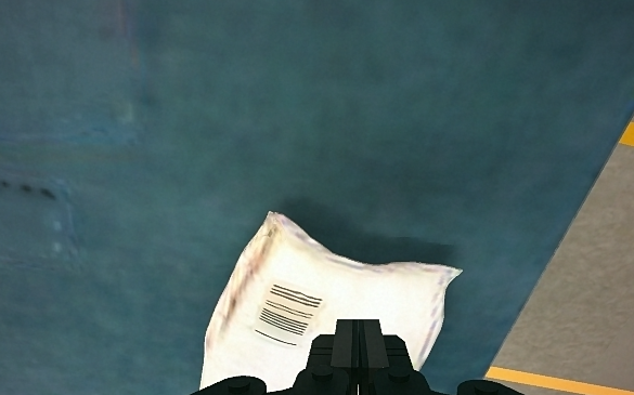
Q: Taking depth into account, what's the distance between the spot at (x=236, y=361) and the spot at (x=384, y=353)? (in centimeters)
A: 13.5 cm
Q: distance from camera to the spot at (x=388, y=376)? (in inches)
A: 4.2 in
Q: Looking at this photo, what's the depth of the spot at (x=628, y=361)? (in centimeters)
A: 134.7 cm
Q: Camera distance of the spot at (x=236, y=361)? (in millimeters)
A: 238 mm
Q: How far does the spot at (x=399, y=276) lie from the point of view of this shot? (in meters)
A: 0.212 m
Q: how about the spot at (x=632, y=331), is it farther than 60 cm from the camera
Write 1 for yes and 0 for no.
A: 1
